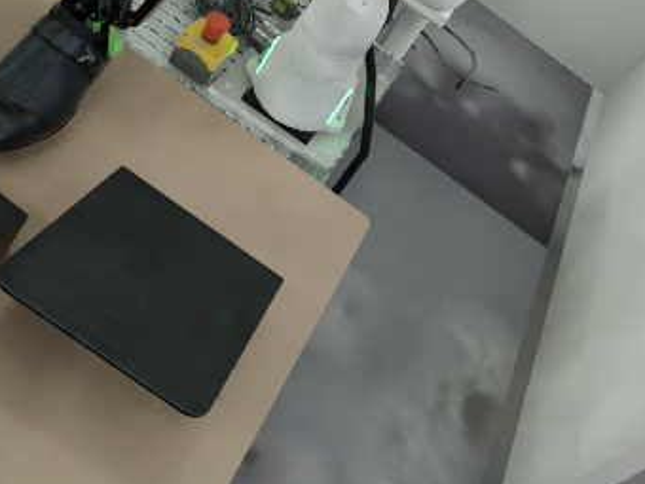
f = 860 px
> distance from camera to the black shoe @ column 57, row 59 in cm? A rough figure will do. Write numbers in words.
Ninety-three centimetres.
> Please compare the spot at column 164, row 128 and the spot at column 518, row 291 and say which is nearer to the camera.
The spot at column 164, row 128.
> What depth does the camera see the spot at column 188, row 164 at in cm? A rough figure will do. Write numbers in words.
One hundred seven centimetres.
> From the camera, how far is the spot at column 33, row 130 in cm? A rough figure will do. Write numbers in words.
Ninety-two centimetres.
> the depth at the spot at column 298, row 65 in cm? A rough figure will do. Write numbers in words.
One hundred twenty-nine centimetres.
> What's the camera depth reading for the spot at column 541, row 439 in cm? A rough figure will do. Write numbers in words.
Two hundred fifteen centimetres.
